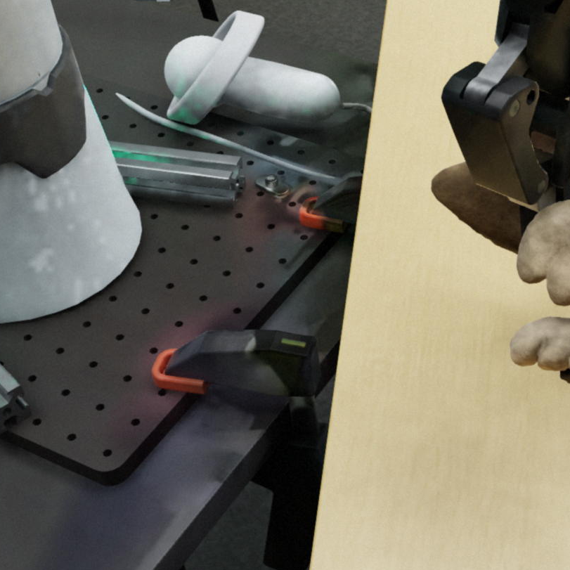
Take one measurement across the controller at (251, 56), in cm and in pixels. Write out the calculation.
Real size ~ 6.7 cm
Endpoints: (251, 13), (252, 111)
Apparent size = sqrt((252 - 251)**2 + (111 - 13)**2) = 98 px
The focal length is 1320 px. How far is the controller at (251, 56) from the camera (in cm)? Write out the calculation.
Depth = focal length * real size / apparent size = 1320 * 6.7 / 98 = 90.2 cm
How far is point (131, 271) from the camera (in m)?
0.83
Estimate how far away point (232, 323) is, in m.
0.80
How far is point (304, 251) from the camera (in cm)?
83.8
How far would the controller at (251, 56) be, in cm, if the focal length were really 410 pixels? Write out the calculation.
Depth = focal length * real size / apparent size = 410 * 6.7 / 98 = 28.0 cm
